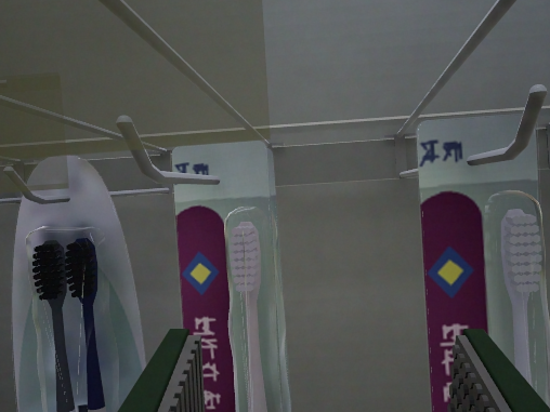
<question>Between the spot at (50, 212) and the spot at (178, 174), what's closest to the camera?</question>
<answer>the spot at (178, 174)</answer>
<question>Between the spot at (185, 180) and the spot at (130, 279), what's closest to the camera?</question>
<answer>the spot at (185, 180)</answer>
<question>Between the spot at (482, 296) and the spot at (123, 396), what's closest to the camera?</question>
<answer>the spot at (482, 296)</answer>
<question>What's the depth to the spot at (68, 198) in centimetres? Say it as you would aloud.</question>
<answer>twenty-nine centimetres</answer>
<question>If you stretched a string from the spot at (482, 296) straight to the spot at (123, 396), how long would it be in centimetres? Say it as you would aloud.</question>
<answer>nineteen centimetres</answer>
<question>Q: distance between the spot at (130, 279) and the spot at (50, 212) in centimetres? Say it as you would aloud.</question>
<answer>five centimetres</answer>
